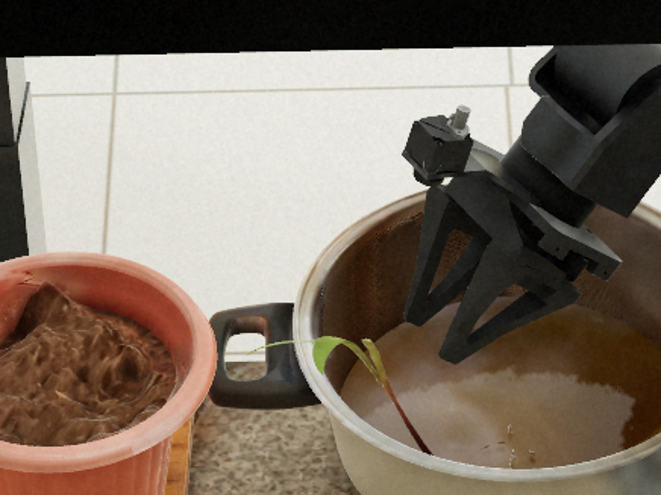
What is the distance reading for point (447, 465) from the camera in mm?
1926

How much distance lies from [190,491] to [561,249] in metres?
0.310

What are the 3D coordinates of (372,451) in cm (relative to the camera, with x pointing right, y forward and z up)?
(2.3, 197.3, -11.5)

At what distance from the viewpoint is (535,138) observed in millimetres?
1880

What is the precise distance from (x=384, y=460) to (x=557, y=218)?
18.1 centimetres

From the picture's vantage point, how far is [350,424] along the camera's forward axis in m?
1.950

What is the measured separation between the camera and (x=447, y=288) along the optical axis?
1945 mm

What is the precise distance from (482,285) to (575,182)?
7.6cm

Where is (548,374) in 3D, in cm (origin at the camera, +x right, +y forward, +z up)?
(12.9, 208.9, -7.6)

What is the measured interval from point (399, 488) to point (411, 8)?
82.5cm

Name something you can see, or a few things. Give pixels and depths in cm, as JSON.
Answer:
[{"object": "green seedling", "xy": [322, 344], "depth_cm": 187.6}]

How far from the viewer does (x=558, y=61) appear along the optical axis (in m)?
1.899

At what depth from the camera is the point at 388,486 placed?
6.514 feet

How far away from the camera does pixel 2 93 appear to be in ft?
8.127

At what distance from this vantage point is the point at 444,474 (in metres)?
1.943
